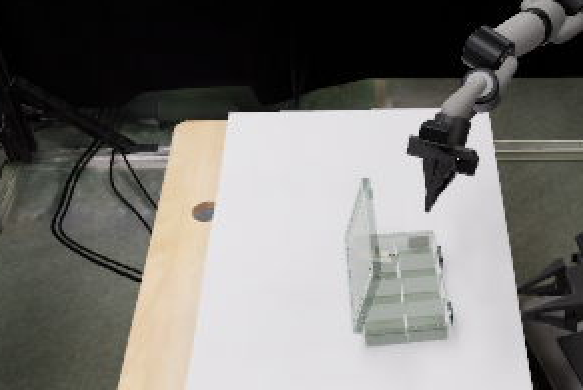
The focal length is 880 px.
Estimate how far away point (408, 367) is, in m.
1.295
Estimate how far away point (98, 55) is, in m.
2.574
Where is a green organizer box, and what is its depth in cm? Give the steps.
Location: (420, 313)
Endpoints: (347, 264), (443, 256)
Size in pixels = √((443 - 347)² + (264 - 256)²) = 96 px
True size ≈ 15.3 cm
Depth = focal length × true size / size in pixels = 880 × 15.3 / 96 = 140.2 cm
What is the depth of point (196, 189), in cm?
158.2
